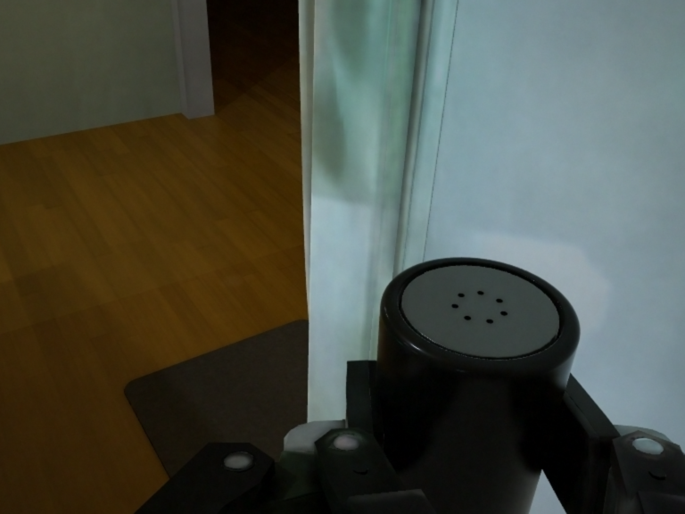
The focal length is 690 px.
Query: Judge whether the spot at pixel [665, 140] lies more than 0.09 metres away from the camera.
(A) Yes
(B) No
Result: (A)
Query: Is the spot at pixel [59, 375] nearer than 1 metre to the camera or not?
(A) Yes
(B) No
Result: (B)
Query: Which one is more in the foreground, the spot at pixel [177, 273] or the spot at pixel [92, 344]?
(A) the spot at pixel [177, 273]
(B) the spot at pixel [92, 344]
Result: (B)
